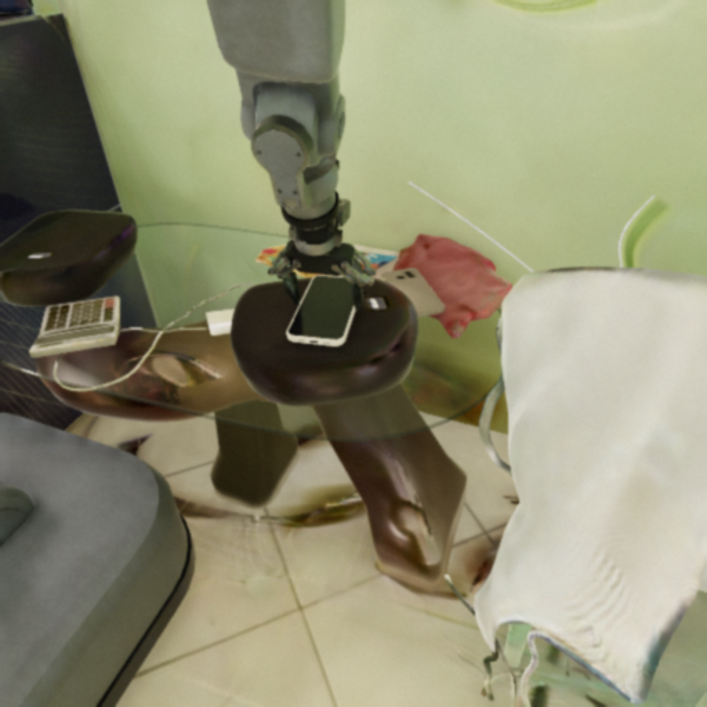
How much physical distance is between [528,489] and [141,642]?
2.215 ft

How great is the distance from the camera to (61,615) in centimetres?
72.0

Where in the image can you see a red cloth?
(467, 297)

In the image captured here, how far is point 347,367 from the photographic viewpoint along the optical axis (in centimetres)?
73.3

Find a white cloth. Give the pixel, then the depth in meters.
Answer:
(630, 352), 0.436 meters

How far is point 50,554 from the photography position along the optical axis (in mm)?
779

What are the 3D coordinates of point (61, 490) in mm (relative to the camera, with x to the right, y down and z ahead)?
(-471, 222, 866)

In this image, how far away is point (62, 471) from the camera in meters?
0.897

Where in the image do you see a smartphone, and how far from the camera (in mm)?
[334,297], 807 mm

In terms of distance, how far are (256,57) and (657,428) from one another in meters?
0.436

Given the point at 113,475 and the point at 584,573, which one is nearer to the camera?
the point at 584,573

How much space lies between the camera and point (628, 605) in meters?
0.459

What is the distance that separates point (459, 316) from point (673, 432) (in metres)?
0.500

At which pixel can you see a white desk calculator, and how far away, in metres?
[93,332], 0.871 metres

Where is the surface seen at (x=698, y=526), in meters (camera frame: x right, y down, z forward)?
(0.258, 0.130, 0.402)

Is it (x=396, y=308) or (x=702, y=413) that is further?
(x=396, y=308)

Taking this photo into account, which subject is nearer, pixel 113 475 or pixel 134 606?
pixel 134 606

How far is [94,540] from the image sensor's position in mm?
800

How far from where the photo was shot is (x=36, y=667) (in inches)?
26.68

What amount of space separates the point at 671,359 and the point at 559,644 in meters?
0.285

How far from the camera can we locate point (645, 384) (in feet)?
1.397
